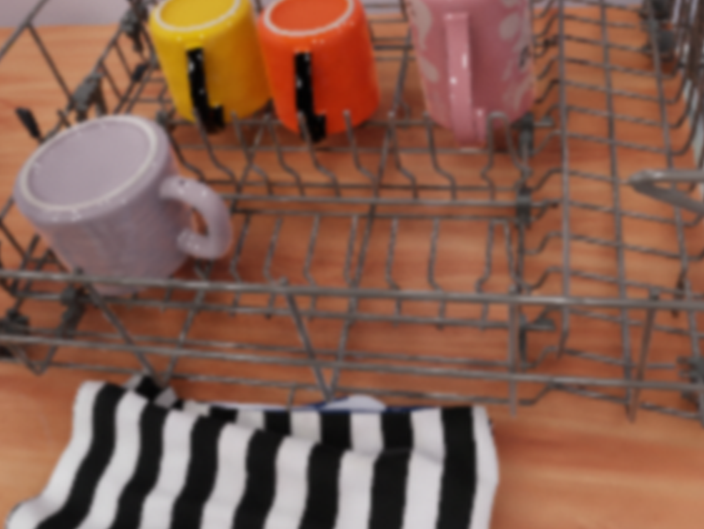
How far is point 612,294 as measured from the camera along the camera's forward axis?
0.516 m

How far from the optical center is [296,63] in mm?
536

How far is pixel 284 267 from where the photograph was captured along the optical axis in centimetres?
57.8

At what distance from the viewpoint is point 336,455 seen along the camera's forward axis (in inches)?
17.23

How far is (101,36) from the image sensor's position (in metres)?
0.814

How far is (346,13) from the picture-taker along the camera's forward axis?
54.4 cm

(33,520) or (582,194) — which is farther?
(582,194)

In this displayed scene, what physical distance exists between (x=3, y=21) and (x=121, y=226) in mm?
541

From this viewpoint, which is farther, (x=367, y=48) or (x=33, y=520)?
(x=367, y=48)

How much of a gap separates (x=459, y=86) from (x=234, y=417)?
0.259 metres

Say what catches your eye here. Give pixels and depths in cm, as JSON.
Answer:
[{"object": "light purple cup", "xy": [139, 224], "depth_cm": 47.9}, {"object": "orange cup", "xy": [341, 71], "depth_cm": 55.5}, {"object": "grey wire dish rack", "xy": [700, 389], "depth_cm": 36.6}, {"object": "pink cup", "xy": [494, 51], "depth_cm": 51.0}]

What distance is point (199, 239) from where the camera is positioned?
0.519 m

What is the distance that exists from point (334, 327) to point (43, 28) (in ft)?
1.802

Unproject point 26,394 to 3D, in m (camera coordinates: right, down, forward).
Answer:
(-0.230, 0.090, 0.548)

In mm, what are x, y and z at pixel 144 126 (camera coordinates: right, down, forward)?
(-139, -93, 502)

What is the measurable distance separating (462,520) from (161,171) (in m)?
0.272

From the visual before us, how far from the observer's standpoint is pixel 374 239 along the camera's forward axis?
1.901 ft
